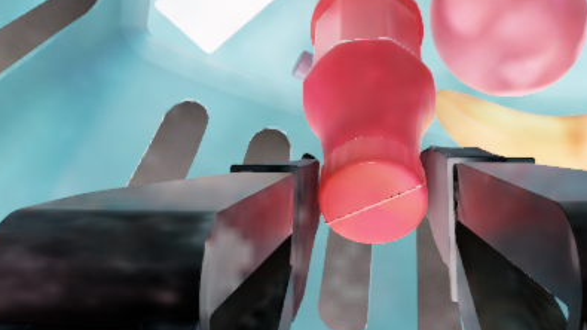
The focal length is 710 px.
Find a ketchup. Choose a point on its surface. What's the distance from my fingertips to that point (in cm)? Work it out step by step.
Where the fingertips would meet: at (369, 164), depth ≈ 14.2 cm
Ketchup: at (388, 79), depth ≈ 14.4 cm
Ahead = object depth - fingertip depth = 14.4 - 14.2 = 0.2 cm
Right of the fingertips ≈ 0.4 cm
Down from the fingertips ≈ -1.7 cm
Distance = √(ahead² + right² + down²) = √(0.2² + 0.4² + (-1.7)²) = 1.8 cm
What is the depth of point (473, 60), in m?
0.189
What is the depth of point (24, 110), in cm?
18.6
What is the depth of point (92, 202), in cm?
7.3
